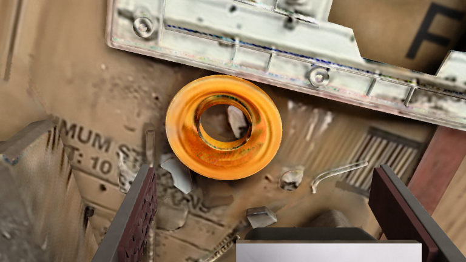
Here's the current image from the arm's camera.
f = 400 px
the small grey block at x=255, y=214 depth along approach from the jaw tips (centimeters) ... 6.4
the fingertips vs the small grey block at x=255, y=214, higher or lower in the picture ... higher
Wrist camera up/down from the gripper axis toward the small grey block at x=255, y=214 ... down
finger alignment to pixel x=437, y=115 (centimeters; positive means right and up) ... [9.9, 1.3]
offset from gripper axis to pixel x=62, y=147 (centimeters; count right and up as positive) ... [-12.2, -1.7]
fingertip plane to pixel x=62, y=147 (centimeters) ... 7.5
